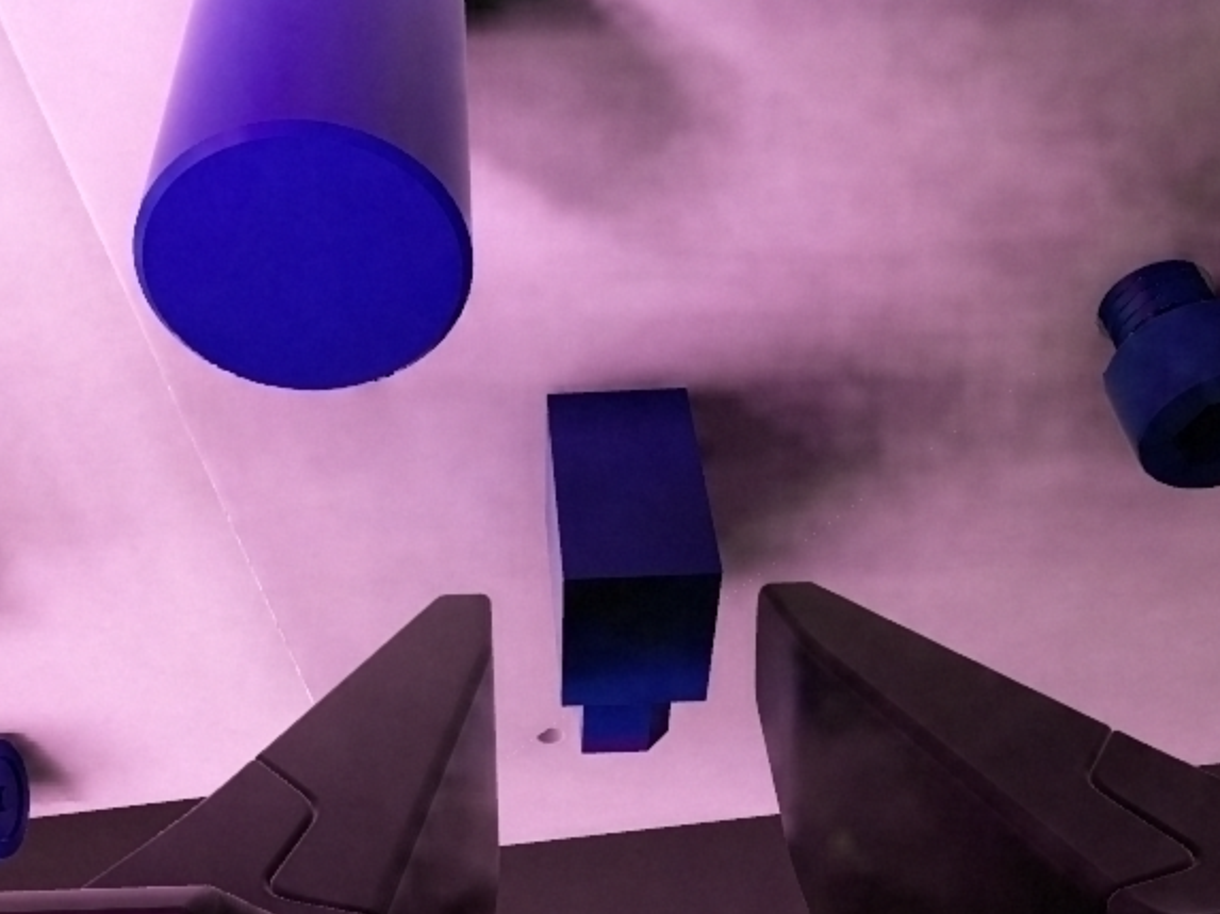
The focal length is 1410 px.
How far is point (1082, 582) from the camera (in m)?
0.141
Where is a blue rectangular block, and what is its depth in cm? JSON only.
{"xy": [631, 476], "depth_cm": 11.3}
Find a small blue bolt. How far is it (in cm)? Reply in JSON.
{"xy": [1214, 356], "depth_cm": 10.3}
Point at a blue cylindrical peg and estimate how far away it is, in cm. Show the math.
Pixel: (311, 33)
Endpoints: (168, 95), (468, 95)
Apparent size = 468 - 168 = 300 px
Actual size ≈ 1.5 cm
Depth = focal length × actual size / apparent size = 1410 × 1.5 / 300 = 7.0 cm
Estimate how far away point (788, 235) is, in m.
0.110
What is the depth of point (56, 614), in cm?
16.3
